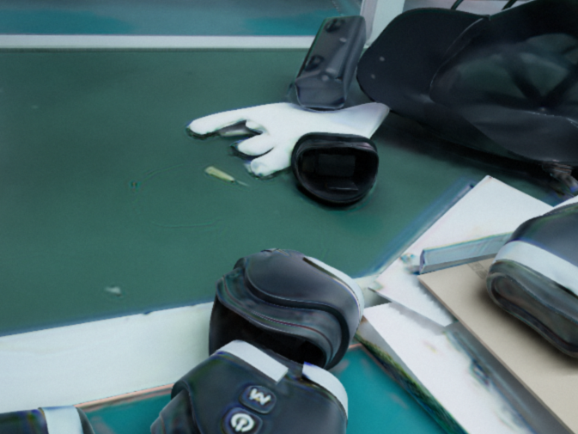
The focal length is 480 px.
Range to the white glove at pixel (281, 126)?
about 14.3in
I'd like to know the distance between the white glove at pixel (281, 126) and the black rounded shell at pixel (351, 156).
about 3.2in
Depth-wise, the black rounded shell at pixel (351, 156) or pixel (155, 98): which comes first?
the black rounded shell at pixel (351, 156)
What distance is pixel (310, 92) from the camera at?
about 15.3in
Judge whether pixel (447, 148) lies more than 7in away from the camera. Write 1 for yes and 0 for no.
1
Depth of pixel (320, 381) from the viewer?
about 5.8in
